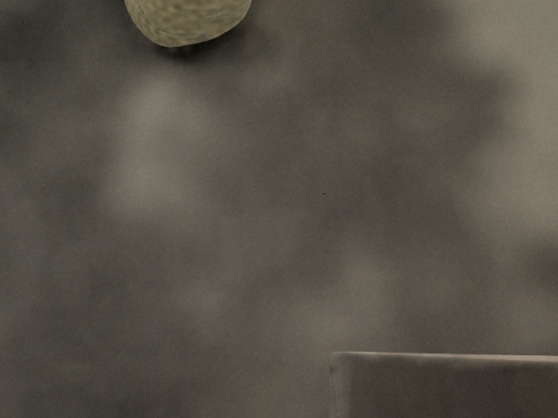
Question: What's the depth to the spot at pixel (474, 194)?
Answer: The spot at pixel (474, 194) lies at roughly 18.7 centimetres from the camera.

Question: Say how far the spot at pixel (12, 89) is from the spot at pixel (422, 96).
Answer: The 3D distance between the spot at pixel (12, 89) and the spot at pixel (422, 96) comes to 9.9 centimetres.

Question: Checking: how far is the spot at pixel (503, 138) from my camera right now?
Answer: The camera sees the spot at pixel (503, 138) at a depth of 19.1 centimetres.

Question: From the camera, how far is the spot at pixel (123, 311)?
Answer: In this image, the depth of the spot at pixel (123, 311) is roughly 17.7 centimetres.

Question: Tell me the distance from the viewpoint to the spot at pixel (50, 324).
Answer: The spot at pixel (50, 324) is at a depth of 17.5 centimetres.

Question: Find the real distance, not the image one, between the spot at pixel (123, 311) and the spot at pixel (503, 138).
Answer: A straight line from the spot at pixel (123, 311) to the spot at pixel (503, 138) would be 9.7 centimetres long.

